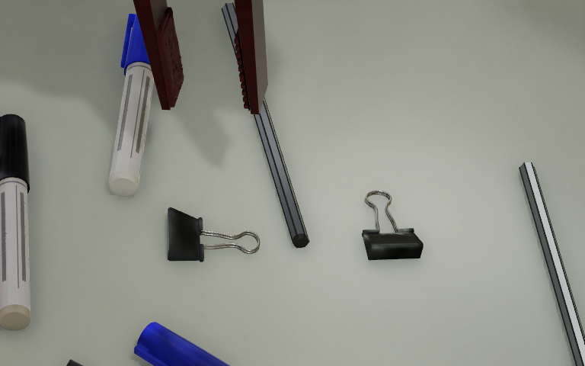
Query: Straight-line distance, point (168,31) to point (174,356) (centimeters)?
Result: Somewhere around 14.7 centimetres.
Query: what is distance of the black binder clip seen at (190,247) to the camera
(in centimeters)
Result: Maybe 89.4 centimetres.
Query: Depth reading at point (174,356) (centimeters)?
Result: Around 83.2 centimetres.
